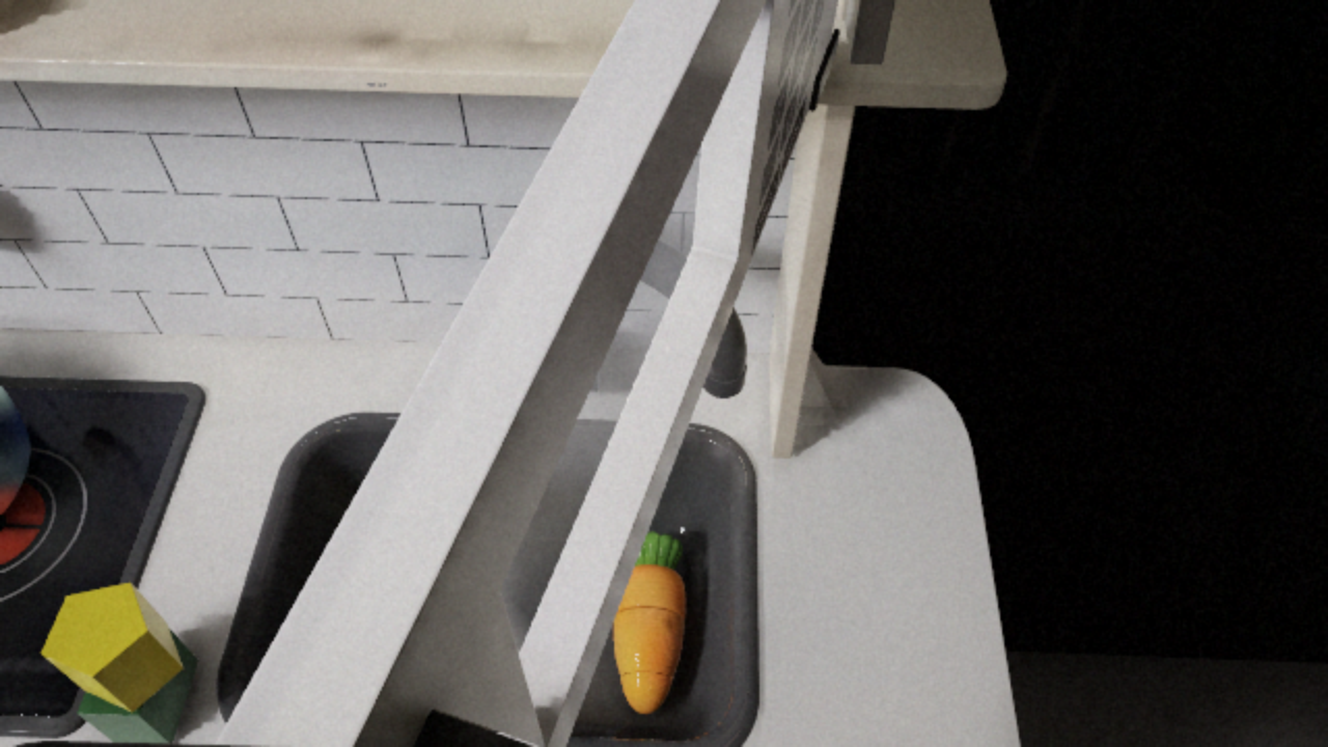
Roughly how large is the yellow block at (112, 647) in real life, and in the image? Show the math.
Physical span ≈ 5.3 cm
Opposite edges: (66, 596), (153, 692)
Apparent span = √((153 - 66)² + (692 - 596)²) = 130 px
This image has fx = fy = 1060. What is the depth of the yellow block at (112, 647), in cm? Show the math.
Distance from the camera = focal length × physical span / apparent span = 1060 × 5.3 / 130 = 43.2 cm
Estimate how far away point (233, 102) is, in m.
0.469
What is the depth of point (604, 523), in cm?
21.3
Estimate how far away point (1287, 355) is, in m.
1.290
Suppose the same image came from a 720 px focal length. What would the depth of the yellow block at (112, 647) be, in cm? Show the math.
Distance from the camera = focal length × physical span / apparent span = 720 × 5.3 / 130 = 29.4 cm
